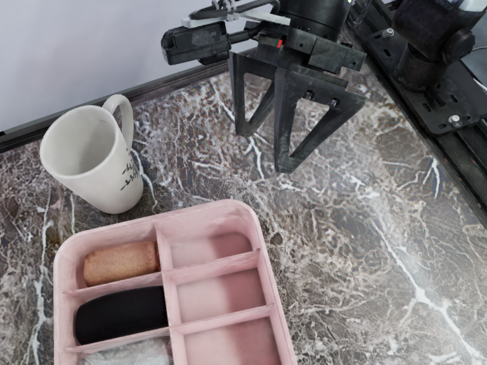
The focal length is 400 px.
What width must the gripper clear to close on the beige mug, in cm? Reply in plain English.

About 9.9 cm.

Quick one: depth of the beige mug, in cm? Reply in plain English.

It's roughly 53.1 cm from the lens.

